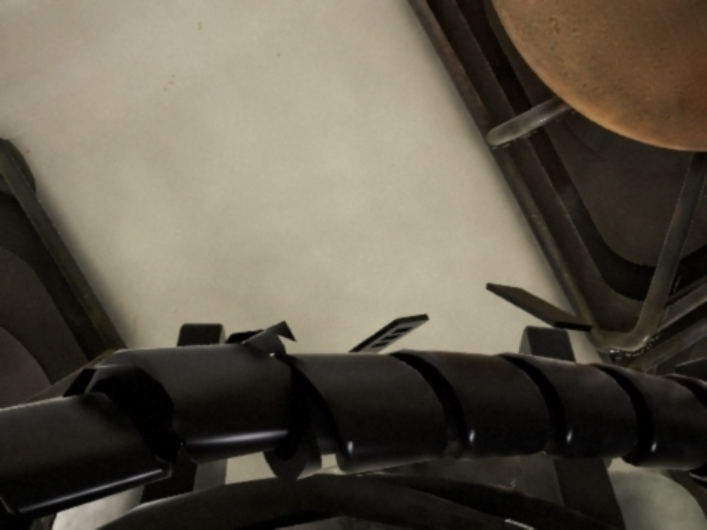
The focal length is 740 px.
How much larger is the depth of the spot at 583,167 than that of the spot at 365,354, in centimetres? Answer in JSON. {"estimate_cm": 27.3}
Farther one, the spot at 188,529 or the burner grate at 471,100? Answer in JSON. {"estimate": "burner grate at 471,100"}
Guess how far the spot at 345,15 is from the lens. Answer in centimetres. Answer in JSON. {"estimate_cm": 30.0}
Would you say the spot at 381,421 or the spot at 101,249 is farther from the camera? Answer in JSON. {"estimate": "spot at 101,249"}
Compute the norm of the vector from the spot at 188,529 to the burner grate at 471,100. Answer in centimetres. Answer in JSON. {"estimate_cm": 25.5}
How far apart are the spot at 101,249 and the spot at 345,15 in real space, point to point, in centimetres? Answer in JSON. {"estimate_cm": 13.7}
